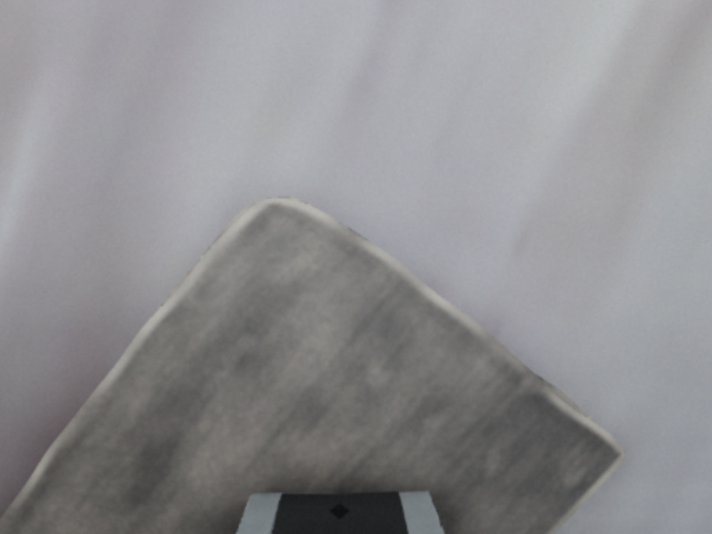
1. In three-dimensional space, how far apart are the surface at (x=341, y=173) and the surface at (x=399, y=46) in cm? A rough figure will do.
2 cm.
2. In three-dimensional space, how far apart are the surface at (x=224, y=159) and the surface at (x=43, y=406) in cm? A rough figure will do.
5 cm.
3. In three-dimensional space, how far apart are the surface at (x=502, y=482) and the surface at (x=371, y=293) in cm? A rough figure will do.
4 cm.
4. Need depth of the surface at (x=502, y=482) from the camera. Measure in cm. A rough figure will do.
8 cm.
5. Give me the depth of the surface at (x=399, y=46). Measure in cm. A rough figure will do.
7 cm.
